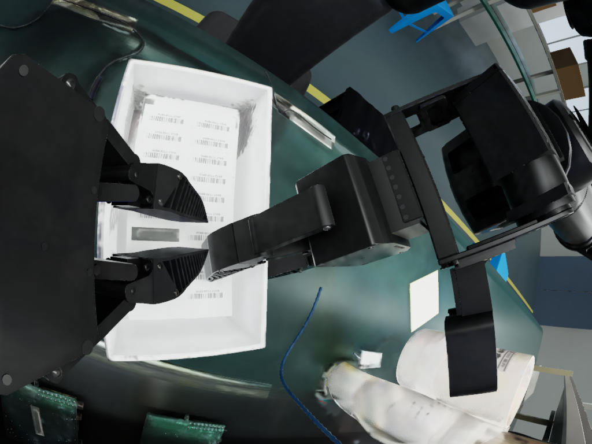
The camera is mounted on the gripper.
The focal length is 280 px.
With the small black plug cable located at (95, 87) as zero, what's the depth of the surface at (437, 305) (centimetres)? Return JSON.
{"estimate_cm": 29.7}
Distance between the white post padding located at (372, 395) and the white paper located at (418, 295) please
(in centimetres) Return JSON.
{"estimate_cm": 25.4}
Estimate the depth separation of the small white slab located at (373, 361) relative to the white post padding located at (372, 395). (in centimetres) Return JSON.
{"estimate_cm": 13.3}
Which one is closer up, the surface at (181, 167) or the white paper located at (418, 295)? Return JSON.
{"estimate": "surface at (181, 167)"}
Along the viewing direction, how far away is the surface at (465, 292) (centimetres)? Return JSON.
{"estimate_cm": 12.2}
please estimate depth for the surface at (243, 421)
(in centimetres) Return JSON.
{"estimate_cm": 28.6}
